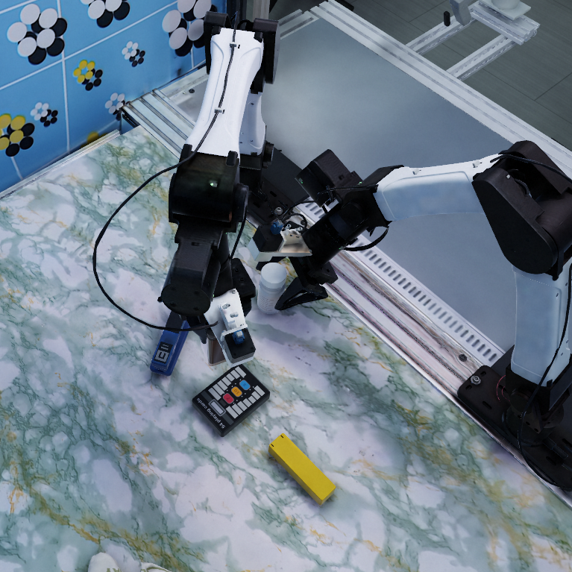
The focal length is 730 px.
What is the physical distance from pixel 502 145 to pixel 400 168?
0.556 m

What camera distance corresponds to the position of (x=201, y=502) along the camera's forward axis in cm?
100.5

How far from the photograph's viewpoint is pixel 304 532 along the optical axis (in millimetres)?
997

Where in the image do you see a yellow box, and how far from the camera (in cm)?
(301, 466), 102.4 cm

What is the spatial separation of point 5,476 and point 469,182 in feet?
2.371

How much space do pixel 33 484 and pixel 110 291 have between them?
0.325 m

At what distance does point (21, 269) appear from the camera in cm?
118.5

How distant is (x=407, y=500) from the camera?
3.402ft

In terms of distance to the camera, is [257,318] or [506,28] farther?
[506,28]

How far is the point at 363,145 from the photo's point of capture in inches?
55.81

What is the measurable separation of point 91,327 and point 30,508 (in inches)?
11.28

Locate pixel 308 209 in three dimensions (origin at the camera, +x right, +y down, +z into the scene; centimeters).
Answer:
(4.0, -13.8, 131.2)

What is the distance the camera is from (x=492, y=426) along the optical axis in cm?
111.4

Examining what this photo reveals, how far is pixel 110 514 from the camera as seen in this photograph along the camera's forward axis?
0.982m

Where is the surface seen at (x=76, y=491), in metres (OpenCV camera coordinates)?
(-0.286, 0.280, 0.994)

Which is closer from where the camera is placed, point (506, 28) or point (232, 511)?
point (232, 511)

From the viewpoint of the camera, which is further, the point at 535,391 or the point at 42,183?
the point at 42,183

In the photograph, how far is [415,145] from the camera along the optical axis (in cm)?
143.0
